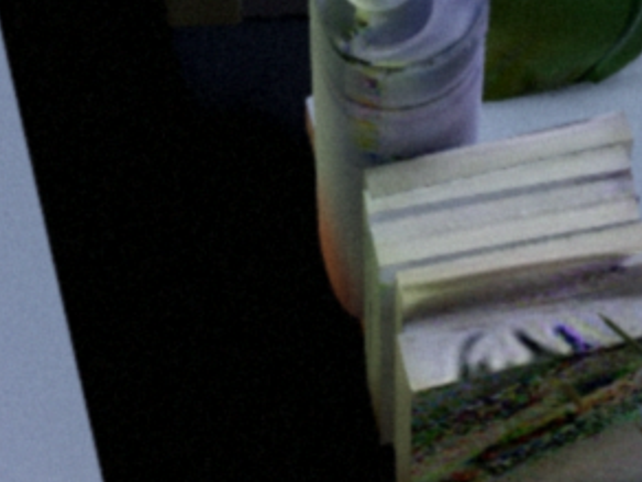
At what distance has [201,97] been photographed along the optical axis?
7.085 ft

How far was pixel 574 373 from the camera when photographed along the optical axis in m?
1.10

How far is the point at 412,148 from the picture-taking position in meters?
1.11

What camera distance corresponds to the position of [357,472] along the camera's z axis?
79.82 inches

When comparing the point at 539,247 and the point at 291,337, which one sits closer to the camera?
the point at 539,247

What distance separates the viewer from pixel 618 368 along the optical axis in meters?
1.11

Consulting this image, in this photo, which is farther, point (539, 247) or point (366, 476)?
point (366, 476)

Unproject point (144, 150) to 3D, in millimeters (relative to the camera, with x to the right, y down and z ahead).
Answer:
(-130, -66, 2141)

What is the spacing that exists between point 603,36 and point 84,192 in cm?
89.2

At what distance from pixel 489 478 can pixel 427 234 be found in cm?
13.7

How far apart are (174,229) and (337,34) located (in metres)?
1.06

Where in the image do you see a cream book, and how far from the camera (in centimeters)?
[570, 216], 109.2 centimeters

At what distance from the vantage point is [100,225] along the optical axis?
6.938 ft

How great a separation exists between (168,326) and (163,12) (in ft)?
0.85

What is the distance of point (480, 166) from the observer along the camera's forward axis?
1.10 metres

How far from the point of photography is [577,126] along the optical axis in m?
1.11

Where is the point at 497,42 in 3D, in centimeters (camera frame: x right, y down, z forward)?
(7.9, -8.8, 128.9)
